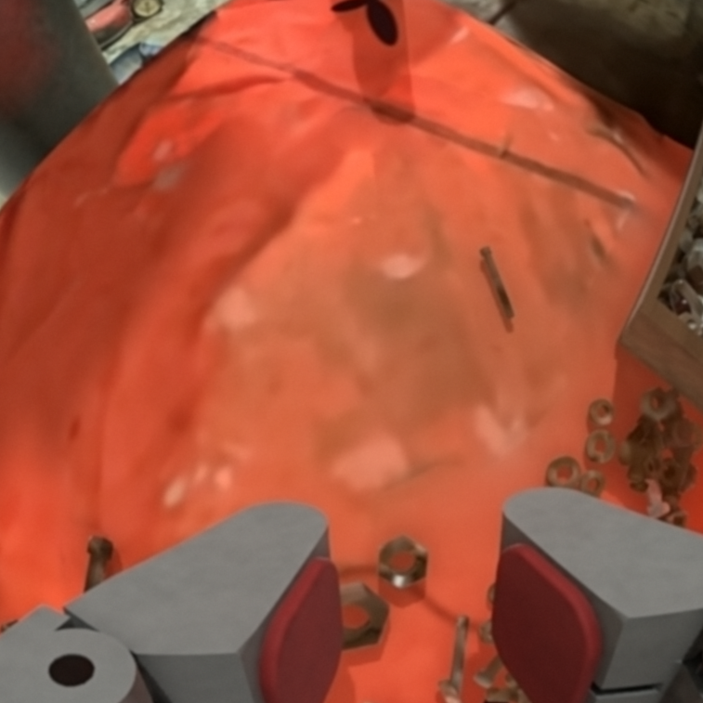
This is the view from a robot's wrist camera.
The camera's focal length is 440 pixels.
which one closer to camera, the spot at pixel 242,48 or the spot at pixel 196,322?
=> The spot at pixel 196,322
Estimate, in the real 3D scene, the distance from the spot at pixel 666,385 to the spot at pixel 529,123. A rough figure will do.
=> Approximately 13 cm
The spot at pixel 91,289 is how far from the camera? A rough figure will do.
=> Approximately 17 cm
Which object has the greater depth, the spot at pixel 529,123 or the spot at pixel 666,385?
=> The spot at pixel 529,123
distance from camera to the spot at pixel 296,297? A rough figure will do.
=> Approximately 16 cm
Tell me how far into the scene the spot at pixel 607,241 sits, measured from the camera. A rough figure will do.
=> Approximately 16 cm
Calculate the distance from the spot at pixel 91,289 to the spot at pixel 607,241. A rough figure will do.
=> Approximately 22 cm
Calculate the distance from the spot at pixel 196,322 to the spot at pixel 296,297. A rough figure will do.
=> Approximately 4 cm
